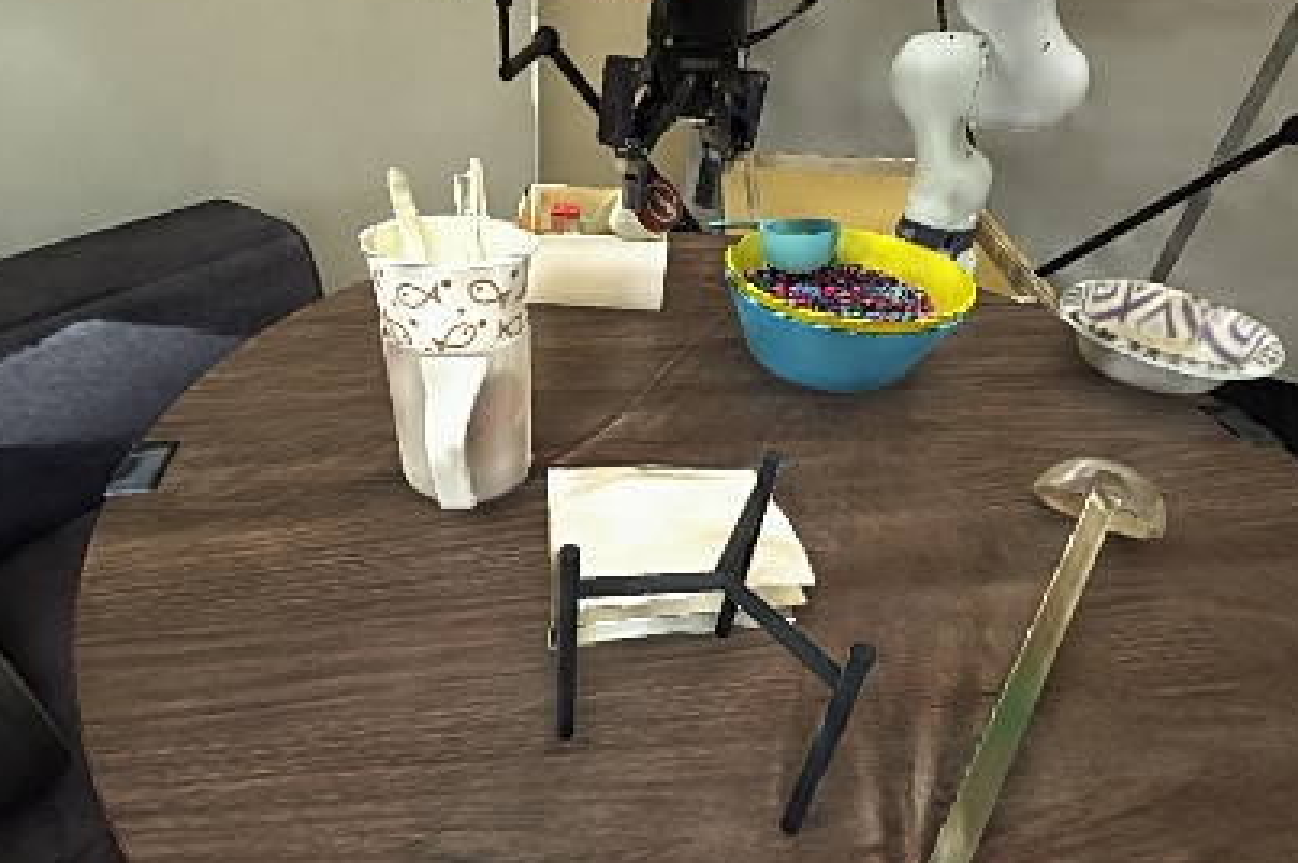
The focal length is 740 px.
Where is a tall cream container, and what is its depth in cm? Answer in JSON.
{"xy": [446, 397], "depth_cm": 36.0}
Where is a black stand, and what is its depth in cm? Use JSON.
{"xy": [793, 639], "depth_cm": 24.1}
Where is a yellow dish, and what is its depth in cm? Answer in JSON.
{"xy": [887, 249], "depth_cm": 59.6}
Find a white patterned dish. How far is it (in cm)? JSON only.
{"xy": [1145, 313], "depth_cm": 62.3}
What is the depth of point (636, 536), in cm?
39.9
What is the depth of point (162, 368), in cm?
137.3
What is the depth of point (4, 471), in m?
1.218
